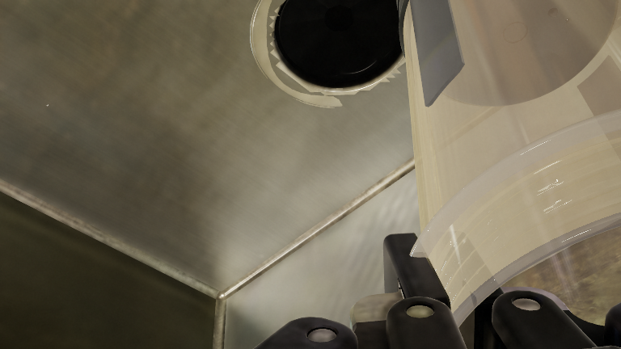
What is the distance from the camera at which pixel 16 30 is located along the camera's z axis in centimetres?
42.6

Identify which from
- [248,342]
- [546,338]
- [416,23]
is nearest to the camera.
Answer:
[546,338]

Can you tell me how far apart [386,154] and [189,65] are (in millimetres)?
158

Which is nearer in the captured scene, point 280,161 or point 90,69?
point 90,69

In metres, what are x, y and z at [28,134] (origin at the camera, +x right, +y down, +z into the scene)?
(-0.198, -0.028, 0.482)

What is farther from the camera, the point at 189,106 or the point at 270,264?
the point at 270,264

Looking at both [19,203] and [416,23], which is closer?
[416,23]

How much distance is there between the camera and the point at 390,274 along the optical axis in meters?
0.159

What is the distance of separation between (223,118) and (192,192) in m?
0.077

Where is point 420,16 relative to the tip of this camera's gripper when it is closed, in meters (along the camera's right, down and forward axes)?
(0.006, -0.072, 0.041)

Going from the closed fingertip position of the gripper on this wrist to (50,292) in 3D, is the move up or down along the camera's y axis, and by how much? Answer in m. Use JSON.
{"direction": "down", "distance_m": 0.061}

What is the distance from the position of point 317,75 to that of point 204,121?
86 millimetres

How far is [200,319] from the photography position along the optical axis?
1.923ft

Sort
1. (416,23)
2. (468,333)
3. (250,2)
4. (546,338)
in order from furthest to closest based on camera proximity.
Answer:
1. (250,2)
2. (416,23)
3. (468,333)
4. (546,338)

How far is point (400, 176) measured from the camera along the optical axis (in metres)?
0.517

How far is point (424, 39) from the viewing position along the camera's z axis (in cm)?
20.0

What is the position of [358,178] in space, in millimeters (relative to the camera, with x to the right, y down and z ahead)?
(37, 3, 525)

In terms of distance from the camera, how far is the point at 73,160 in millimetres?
501

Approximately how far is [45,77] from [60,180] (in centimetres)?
9.3

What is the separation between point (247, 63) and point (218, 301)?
9.81 inches

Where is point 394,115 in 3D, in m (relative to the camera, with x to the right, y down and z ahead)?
(0.059, -0.042, 0.485)

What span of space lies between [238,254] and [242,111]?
15.1 cm

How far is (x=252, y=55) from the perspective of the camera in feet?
1.475

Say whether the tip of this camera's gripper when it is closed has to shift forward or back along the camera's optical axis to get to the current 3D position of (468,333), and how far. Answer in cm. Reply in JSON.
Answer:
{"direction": "back", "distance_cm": 3.1}

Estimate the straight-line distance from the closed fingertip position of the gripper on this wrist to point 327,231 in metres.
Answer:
0.383

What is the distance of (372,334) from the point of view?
12.7 cm

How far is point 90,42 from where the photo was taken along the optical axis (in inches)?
17.14
